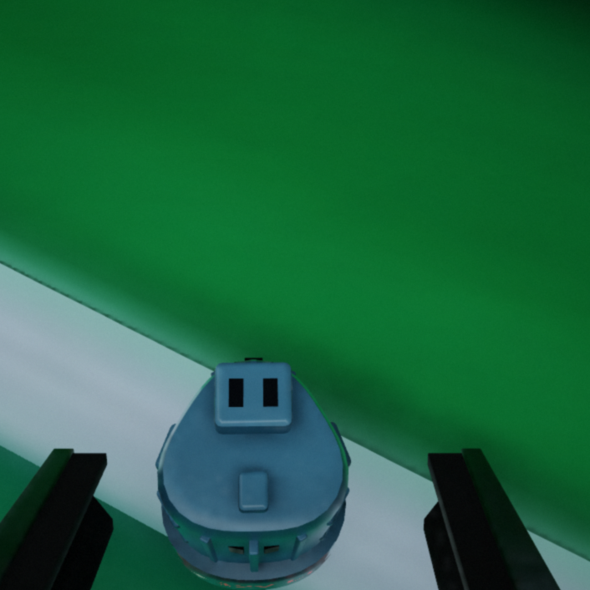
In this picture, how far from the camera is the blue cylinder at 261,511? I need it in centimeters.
Maybe 14.2 centimeters.
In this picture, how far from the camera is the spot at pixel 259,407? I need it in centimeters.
Maybe 14.6 centimeters.
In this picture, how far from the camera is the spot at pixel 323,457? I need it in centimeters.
Maybe 14.8 centimeters.
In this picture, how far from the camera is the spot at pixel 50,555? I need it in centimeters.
Maybe 13.9 centimeters.
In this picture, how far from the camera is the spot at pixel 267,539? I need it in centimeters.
Maybe 14.6 centimeters.
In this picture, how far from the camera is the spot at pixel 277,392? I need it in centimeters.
Maybe 14.7 centimeters.
